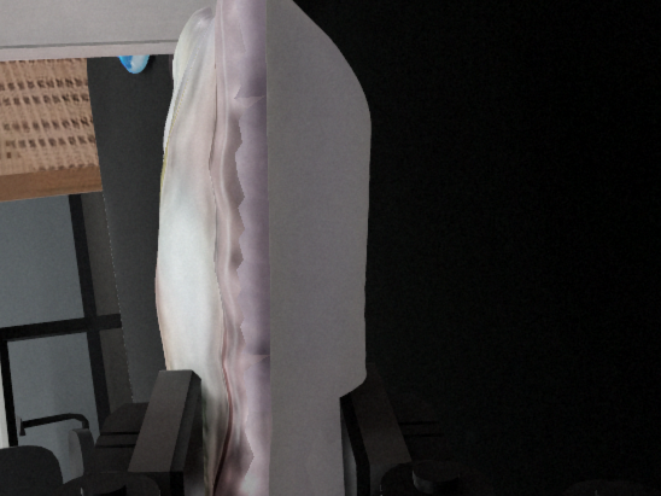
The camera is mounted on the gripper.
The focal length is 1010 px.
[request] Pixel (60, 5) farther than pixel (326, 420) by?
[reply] About 13.1 inches.
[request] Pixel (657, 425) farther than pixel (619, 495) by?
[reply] About 8.6 inches.
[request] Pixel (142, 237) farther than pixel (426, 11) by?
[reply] About 23.7 inches.
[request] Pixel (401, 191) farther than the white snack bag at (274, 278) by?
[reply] About 13.9 inches.
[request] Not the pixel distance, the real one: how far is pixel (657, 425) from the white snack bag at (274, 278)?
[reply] My estimate is 9.4 inches.
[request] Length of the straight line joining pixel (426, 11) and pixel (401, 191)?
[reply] Approximately 3.4 inches.
